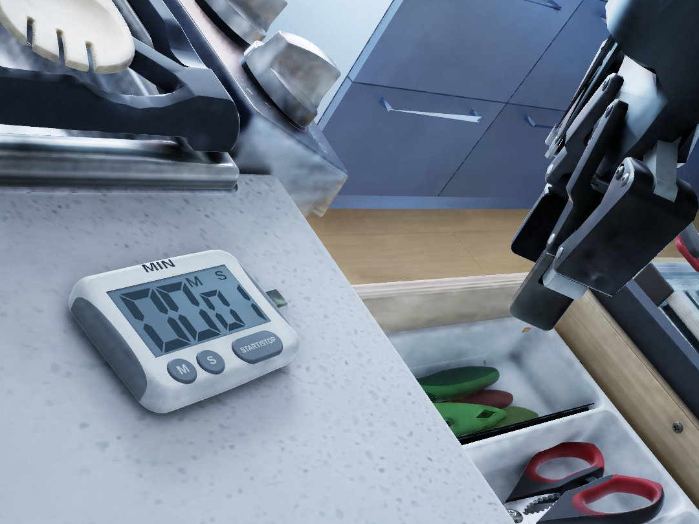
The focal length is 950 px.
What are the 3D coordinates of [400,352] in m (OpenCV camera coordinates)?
(0.036, 0.064, 0.669)

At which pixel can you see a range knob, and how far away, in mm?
(287,63), 521 mm

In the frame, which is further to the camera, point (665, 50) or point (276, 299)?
point (276, 299)

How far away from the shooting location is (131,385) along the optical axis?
0.35 meters

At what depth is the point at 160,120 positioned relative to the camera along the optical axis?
0.43 m

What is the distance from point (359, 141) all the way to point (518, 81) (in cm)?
42.4

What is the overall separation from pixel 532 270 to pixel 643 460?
36.1 centimetres

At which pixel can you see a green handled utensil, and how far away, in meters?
(461, 378), 0.706 meters

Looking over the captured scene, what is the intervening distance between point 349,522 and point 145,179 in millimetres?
184

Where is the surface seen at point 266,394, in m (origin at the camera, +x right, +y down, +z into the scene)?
(-0.034, 0.054, 0.387)

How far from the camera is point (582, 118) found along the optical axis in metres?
0.41

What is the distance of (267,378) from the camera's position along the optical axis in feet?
1.29

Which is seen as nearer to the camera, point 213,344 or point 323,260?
point 213,344

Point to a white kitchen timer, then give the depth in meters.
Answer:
[171, 356], 0.356 meters

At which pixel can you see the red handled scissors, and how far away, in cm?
(575, 507), 63.1 cm

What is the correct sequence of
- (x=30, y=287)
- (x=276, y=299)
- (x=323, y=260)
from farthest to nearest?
(x=323, y=260), (x=276, y=299), (x=30, y=287)

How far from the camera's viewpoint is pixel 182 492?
0.33 metres

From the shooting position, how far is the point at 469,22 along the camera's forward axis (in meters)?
1.92

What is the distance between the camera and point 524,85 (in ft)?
7.25

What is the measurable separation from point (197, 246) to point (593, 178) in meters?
0.18

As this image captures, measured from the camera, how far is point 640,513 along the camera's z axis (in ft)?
2.09
